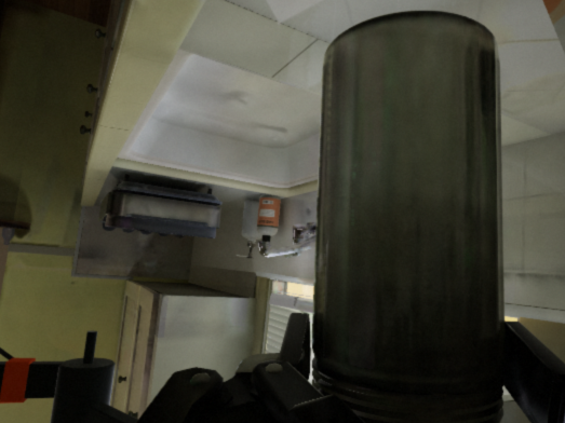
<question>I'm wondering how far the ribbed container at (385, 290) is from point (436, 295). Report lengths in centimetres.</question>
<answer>About 1.5 centimetres.</answer>
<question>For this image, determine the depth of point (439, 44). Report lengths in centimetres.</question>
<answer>About 12.9 centimetres.</answer>
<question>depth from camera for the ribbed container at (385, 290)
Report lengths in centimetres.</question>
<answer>About 12.4 centimetres.</answer>
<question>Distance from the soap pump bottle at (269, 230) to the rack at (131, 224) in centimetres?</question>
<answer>About 39.7 centimetres.</answer>
